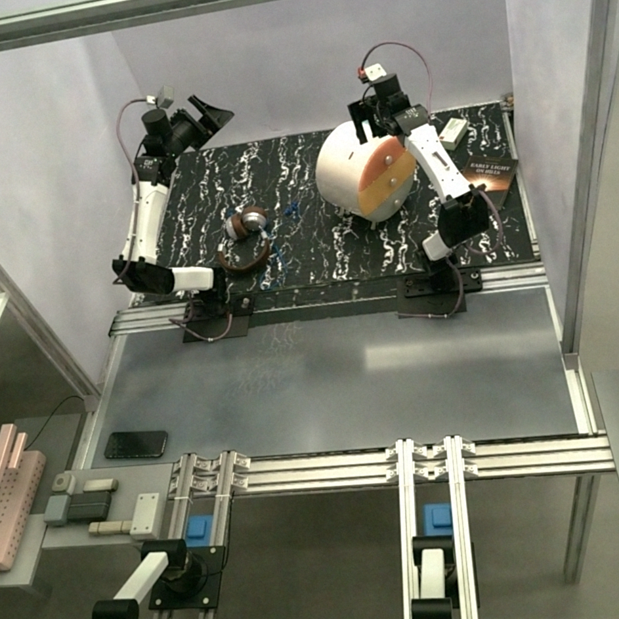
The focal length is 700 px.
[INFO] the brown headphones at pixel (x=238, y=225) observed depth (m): 2.04
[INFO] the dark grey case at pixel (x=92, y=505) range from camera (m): 1.58
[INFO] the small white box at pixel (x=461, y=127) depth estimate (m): 2.15
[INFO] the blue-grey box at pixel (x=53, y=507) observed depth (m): 1.60
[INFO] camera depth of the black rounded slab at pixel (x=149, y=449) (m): 1.67
